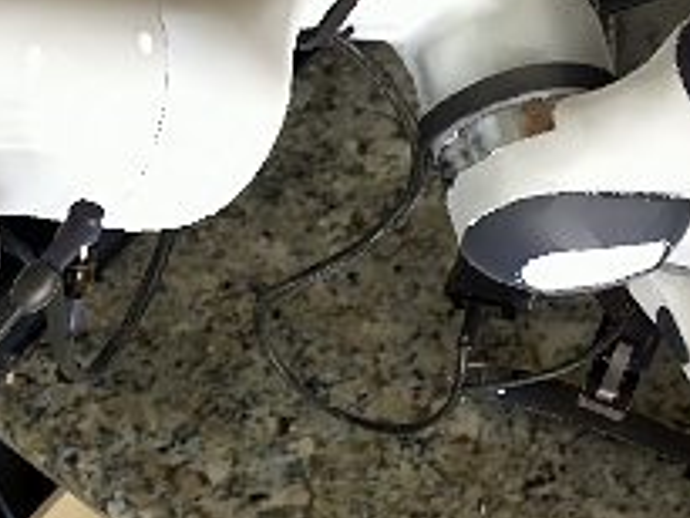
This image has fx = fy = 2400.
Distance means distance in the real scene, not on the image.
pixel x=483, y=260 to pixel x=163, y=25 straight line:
0.244 metres
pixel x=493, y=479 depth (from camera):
1.526 metres
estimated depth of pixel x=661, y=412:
1.536 metres
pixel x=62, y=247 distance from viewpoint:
0.887 metres
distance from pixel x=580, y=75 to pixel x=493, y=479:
0.448 metres
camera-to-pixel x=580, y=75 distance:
1.139 metres
